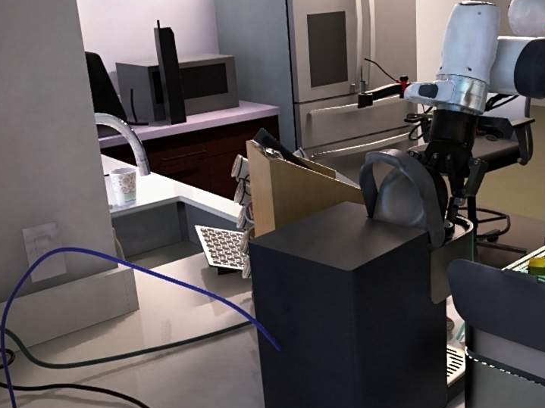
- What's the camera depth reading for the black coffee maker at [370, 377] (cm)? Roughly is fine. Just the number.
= 99
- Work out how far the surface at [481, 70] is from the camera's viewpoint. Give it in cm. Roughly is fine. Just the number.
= 111
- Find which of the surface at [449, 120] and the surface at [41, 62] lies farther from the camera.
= surface at [41, 62]
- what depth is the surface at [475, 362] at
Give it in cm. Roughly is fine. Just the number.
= 99
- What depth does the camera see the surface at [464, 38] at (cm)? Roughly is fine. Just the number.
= 110
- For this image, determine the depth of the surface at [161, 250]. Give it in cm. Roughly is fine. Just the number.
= 249
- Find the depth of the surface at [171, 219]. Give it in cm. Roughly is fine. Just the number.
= 251
